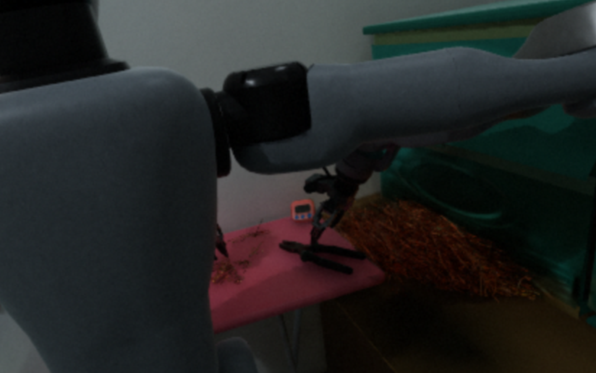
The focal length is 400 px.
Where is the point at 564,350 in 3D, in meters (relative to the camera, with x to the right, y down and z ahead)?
(0.400, 0.252, 0.698)

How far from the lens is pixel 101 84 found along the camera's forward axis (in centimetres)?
30.4

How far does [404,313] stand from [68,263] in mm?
645

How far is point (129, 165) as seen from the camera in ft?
1.037

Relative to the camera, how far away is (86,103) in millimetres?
294

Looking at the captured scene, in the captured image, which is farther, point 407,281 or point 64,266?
point 407,281

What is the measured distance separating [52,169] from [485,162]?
2.534 ft

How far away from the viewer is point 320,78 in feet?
1.368

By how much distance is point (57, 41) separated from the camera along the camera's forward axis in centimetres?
32.6

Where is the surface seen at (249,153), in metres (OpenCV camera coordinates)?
(-0.057, -0.036, 0.437)

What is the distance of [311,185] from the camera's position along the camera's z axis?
2.855ft

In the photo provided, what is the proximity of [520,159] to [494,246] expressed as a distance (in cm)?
20.0

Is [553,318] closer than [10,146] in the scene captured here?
No

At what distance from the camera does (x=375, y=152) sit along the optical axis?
2.622 ft

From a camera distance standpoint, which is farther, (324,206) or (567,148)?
(324,206)

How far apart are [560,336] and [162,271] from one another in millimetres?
669

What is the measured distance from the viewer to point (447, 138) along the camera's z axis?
0.610m
